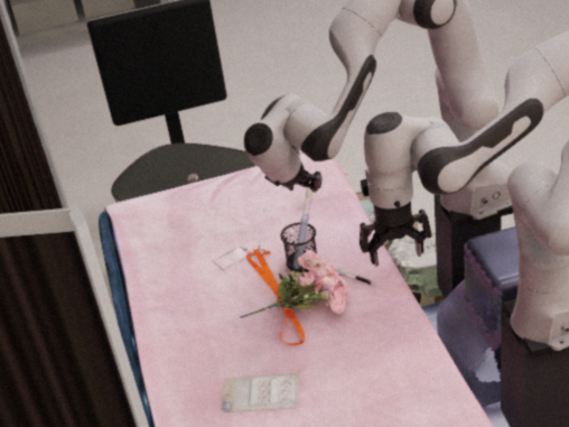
Question: depth from camera for the office chair at (165, 45)
Round it.
Answer: 342 cm

Question: Distance of the orange lanyard at (263, 274) from the lens? Round it.
Answer: 256 cm

Question: How far apart are the office chair at (165, 45) and the orange lanyard at (263, 274) in real space, point to point? Round it.
Answer: 118 cm

Question: Depth ordering question: point (430, 159) in front of point (174, 71) relative to the camera? Yes or no?
Answer: yes

Question: Please compare point (216, 50) and the pink flower bouquet at (300, 294) and say which is nearer to the camera.
Answer: the pink flower bouquet at (300, 294)

Question: When you look at this photo, can you tell me which of the two, point (95, 339) or the black mesh pen holder at (292, 243), is positioned farther away from the camera that took it?
Answer: the black mesh pen holder at (292, 243)

Question: What's the range from the camera to point (484, 247)? Round it.
Answer: 250 cm

Question: What's the camera depth reading for the clear badge holder at (226, 258)? Round it.
Answer: 263 cm

